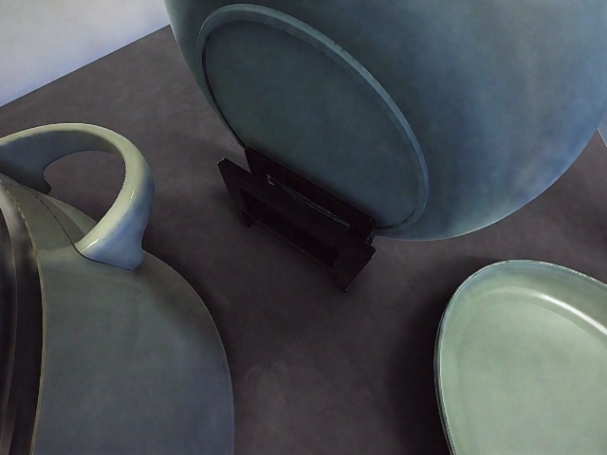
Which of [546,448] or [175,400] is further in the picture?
[546,448]

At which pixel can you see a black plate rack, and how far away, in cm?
(288, 224), 17.2 cm

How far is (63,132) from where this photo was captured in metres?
0.09

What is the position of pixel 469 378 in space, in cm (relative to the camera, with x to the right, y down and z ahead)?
(11.8, 10.7, 14.6)

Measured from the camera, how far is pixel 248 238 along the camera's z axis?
0.664 ft

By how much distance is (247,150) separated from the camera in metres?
0.15

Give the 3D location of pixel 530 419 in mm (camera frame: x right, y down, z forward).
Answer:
(151, 128, 135)

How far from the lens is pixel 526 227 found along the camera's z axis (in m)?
0.22

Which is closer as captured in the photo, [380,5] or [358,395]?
[380,5]

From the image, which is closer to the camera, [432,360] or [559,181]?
[432,360]

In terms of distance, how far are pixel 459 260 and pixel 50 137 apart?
0.28 m

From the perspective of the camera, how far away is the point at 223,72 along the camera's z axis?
0.10 m

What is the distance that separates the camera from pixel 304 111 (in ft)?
0.28

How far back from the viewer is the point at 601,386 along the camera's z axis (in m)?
0.14

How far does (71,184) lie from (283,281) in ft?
0.79

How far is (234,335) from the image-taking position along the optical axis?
0.530ft

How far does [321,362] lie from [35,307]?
0.15 m

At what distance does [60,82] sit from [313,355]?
19.17 inches
